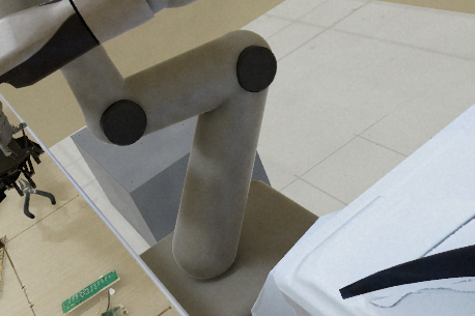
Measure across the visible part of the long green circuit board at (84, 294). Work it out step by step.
Actual size ≈ 9.5 cm
Endpoints: (62, 309), (117, 273)
Size in pixels = √((117 − 62)² + (309 − 273)²) = 66 px
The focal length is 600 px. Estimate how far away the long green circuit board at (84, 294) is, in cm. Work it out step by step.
Depth = focal length × actual size ÷ size in pixels = 600 × 9.5 ÷ 66 = 86.4 cm
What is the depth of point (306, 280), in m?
0.85
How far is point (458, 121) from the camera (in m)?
1.00
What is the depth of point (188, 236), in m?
1.57
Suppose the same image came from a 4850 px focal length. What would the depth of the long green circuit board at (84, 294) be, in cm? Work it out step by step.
Depth = focal length × actual size ÷ size in pixels = 4850 × 9.5 ÷ 66 = 698.1 cm
